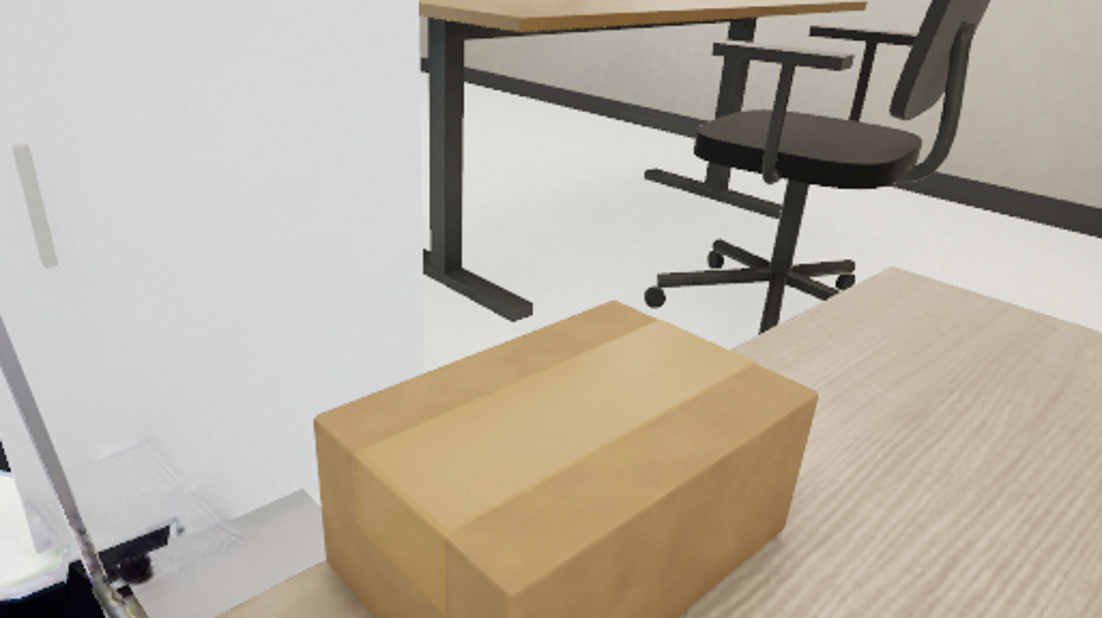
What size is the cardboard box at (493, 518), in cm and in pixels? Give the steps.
Real size ≈ 15.7 cm
Edges: (374, 617), (708, 341)
Size in the image = √((708 - 374)² + (617 - 341)²) = 433 px
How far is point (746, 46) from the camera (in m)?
1.520
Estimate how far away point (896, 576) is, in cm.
27.9
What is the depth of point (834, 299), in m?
0.498
